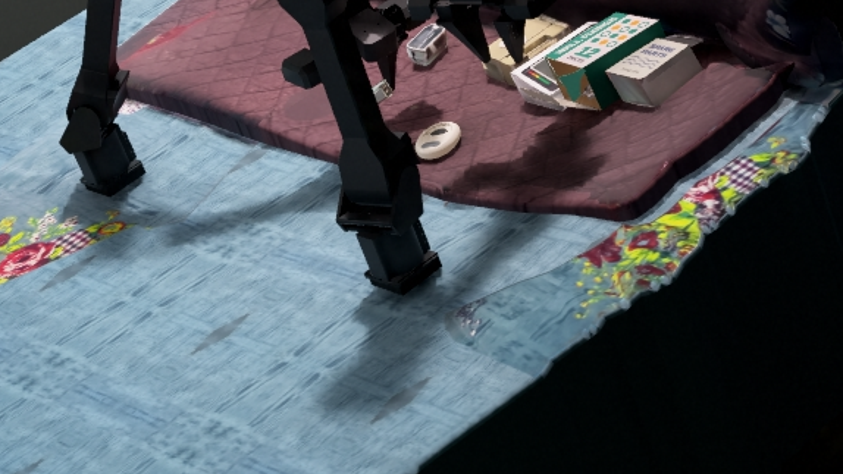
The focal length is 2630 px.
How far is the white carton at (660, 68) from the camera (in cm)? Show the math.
True size: about 9.9 cm
Opposite edges: (619, 95), (691, 50)
Apparent size = sqrt((691 - 619)^2 + (95 - 50)^2) = 85 px
Distance = focal length * true size / apparent size = 2630 * 9.9 / 85 = 306.3 cm
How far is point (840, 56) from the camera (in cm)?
298.6
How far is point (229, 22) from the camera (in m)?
3.70
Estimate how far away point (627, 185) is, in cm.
291.3
